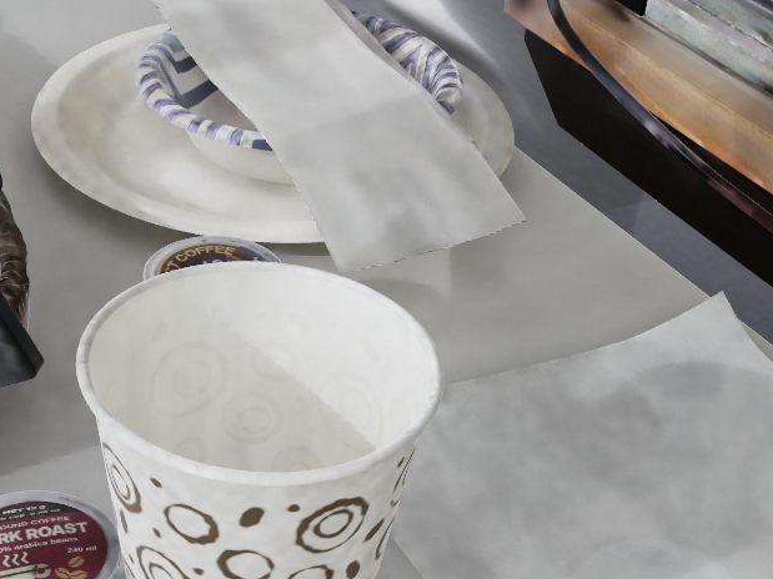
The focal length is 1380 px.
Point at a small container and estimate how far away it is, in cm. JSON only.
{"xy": [4, 560], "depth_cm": 37.3}
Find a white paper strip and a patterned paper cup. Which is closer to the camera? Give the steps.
White paper strip: at (354, 165), depth: about 55.3 cm
Patterned paper cup: at (202, 434), depth: about 39.1 cm
Comparison: 39.1 < 55.3
Closer to the camera: patterned paper cup
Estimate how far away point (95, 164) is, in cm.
62.6
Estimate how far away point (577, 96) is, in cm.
82.5
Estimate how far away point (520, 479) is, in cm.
47.3
